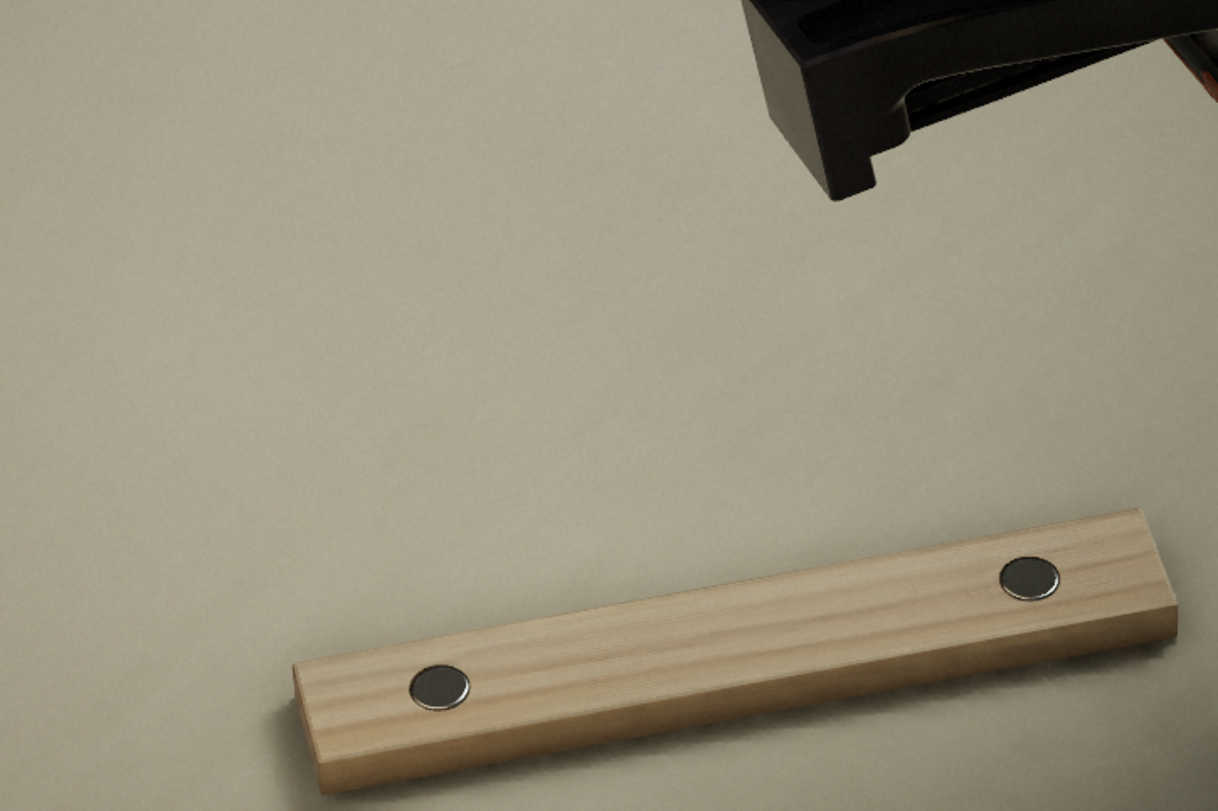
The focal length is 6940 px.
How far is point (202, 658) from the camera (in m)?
0.858
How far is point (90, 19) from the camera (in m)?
0.941
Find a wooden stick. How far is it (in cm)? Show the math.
Position in the image: (631, 695)
Opposite edges: (304, 729), (1165, 570)
Size in the image = sqrt((1165 - 304)^2 + (729 - 570)^2) = 876 px
True size ≈ 10.7 cm
Distance from the camera = focal length * true size / size in the image = 6940 * 10.7 / 876 = 84.8 cm
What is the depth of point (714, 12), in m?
0.934
